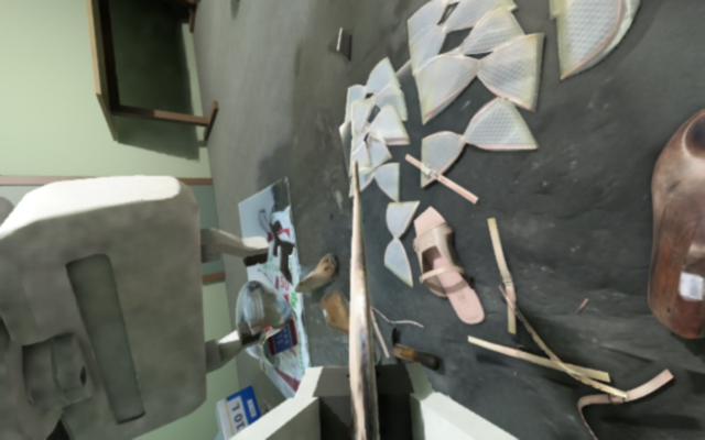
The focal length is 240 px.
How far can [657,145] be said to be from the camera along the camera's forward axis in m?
0.298

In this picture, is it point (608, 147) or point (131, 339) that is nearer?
point (131, 339)

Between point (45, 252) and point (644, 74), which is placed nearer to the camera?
point (45, 252)

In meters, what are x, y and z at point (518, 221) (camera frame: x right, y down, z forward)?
(0.285, 0.003, 0.420)

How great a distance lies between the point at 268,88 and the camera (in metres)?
1.207

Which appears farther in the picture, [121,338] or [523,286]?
[523,286]

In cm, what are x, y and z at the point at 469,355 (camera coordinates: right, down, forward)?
(24.5, 28.4, 51.1)

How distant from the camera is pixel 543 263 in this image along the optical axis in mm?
398

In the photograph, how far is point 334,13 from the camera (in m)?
0.758

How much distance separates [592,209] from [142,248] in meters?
0.502

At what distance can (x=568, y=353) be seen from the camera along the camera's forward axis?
0.383 meters

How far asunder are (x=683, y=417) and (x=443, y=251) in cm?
34.6

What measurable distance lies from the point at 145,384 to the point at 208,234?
11.2 cm

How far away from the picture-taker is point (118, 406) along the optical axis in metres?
0.165

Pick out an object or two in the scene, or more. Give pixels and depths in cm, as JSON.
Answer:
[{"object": "pink sandal", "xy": [447, 277], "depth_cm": 52.5}]

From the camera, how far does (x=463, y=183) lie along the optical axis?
48.9 cm

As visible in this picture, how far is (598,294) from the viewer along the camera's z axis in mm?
350

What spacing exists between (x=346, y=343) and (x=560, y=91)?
878 millimetres
